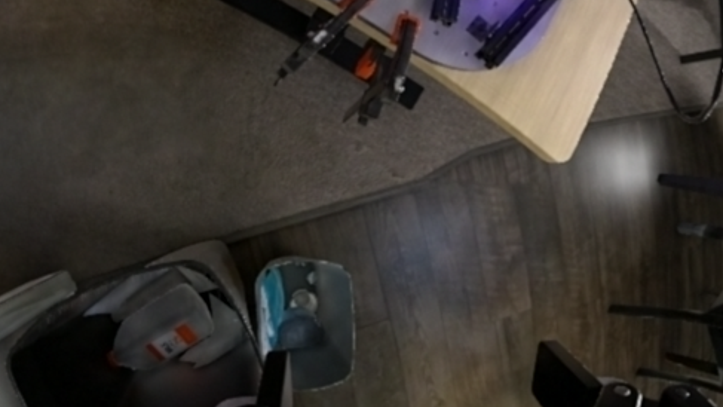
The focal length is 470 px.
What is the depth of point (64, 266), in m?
1.13
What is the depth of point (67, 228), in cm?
111.2
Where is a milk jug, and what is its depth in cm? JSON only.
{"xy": [134, 337], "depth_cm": 91.9}
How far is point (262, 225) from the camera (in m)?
1.21
